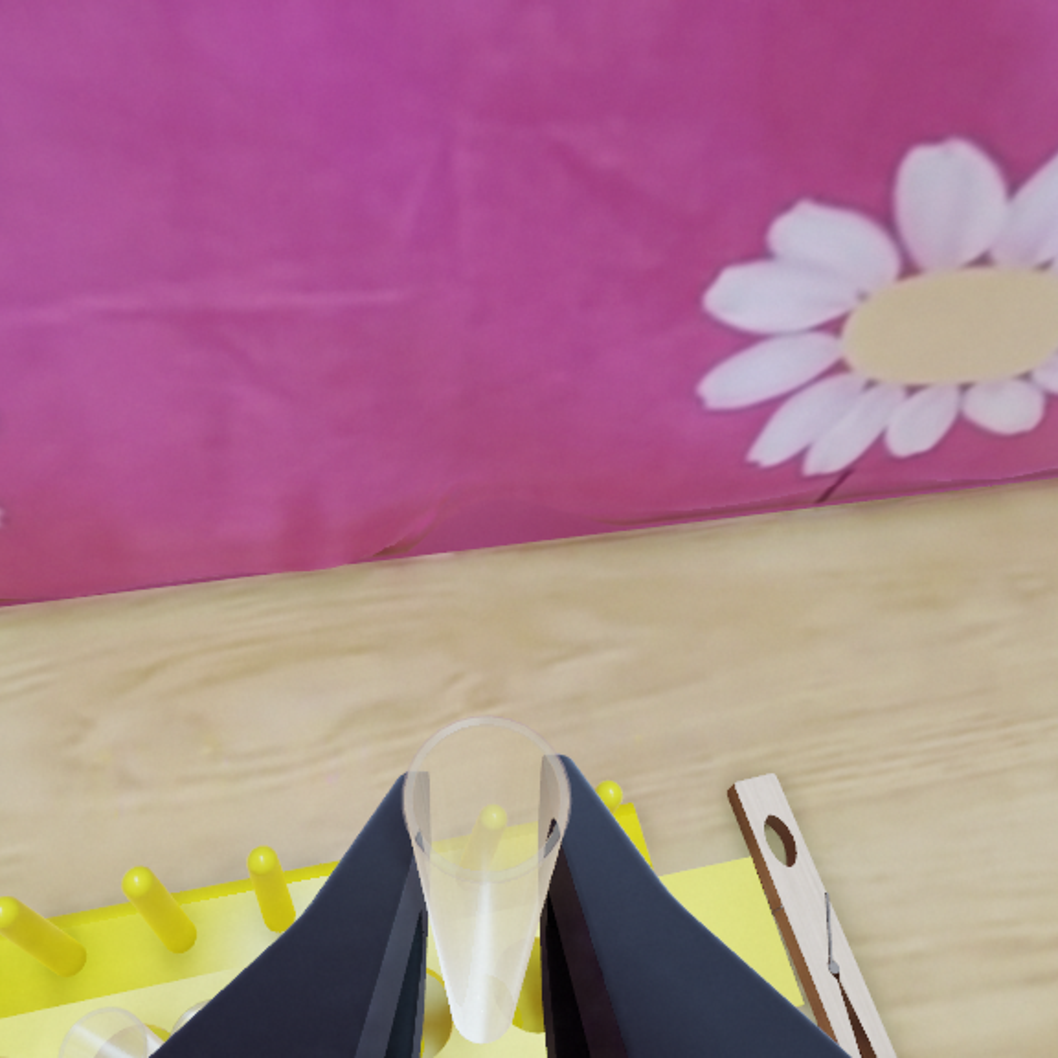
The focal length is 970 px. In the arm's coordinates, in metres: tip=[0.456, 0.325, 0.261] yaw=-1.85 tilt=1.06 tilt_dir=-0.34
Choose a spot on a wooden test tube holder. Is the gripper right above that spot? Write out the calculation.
Wooden test tube holder: pixel (847, 1014)
Spot straight below the gripper: (404, 1031)
Error right in the image ≈ 0.146 m
Error up in the image ≈ 0.009 m
Image right, in the arm's axes = (cos(yaw), sin(yaw)) = (cos(-1.85), sin(-1.85)) = (-0.276, -0.961)
Image up, in the arm's axes = (-sin(yaw), cos(yaw)) = (0.961, -0.276)
Move = error right × image right + error up × image up = 0.146 × (-0.276, -0.961) + 0.009 × (0.961, -0.276) = (-0.032, -0.143) m
Target = tip + move = (0.456, 0.325) + (-0.032, -0.143) = (0.424, 0.182) m
Distance to move = √((-0.032)² + (-0.143)²) = 0.147 m
Lined up (within 0.02 m)? 0.147 ≥ 0.02, so no
